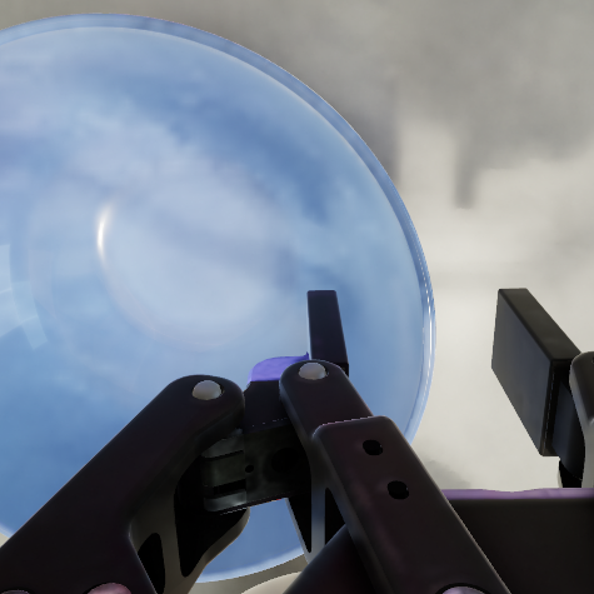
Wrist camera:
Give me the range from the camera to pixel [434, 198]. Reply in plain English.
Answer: 0.221 m or so.
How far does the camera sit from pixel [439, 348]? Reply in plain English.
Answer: 0.240 m or so.
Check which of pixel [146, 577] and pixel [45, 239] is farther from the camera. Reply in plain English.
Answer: Probably pixel [45, 239].
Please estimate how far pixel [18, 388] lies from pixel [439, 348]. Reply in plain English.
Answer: Straight line: 0.141 m.
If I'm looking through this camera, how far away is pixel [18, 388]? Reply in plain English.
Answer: 0.222 m or so.
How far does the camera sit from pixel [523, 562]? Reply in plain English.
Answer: 0.084 m, roughly.
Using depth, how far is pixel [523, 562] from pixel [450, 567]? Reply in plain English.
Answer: Just about 0.015 m.
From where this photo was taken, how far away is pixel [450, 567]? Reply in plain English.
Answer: Close to 0.074 m.
